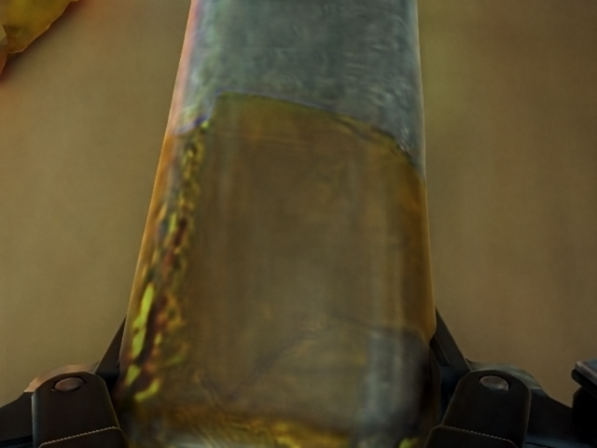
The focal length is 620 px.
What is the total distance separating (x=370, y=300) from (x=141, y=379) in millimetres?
45

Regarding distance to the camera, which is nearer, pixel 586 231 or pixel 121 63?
pixel 586 231

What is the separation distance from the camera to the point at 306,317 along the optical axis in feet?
0.39

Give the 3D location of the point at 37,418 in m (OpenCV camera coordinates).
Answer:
(-0.040, 0.030, 0.095)

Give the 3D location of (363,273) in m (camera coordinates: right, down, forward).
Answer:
(0.013, 0.010, 0.125)

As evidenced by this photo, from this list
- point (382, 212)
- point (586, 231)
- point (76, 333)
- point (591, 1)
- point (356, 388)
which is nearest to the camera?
point (356, 388)

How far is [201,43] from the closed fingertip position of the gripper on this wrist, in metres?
0.08

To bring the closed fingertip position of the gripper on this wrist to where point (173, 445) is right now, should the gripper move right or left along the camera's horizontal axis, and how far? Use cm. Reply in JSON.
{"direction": "left", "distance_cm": 1.8}

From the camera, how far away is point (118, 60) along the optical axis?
244mm

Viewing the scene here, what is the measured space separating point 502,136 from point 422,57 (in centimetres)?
4.9

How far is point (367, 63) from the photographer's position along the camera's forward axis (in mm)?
159

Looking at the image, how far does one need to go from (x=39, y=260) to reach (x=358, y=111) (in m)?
0.11

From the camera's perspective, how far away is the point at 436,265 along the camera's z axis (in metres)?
0.19

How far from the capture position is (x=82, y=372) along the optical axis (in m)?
0.11

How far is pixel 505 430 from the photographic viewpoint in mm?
92

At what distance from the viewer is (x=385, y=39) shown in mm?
165

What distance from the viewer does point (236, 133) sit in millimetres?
143

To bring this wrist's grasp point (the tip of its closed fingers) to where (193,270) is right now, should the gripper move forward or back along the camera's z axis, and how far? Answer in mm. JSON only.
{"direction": "back", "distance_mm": 34}

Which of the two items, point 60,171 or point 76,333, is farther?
point 60,171

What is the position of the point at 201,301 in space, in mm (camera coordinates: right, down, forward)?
(-18, 15, 117)

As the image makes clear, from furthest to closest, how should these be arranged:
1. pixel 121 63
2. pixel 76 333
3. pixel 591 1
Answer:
pixel 591 1, pixel 121 63, pixel 76 333

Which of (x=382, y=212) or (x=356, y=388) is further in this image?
(x=382, y=212)

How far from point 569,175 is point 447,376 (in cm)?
12.6

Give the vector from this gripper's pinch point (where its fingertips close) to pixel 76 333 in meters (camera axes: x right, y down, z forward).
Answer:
(-0.060, 0.004, 0.021)

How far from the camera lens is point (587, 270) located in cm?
19.0

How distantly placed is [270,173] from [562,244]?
0.11 meters
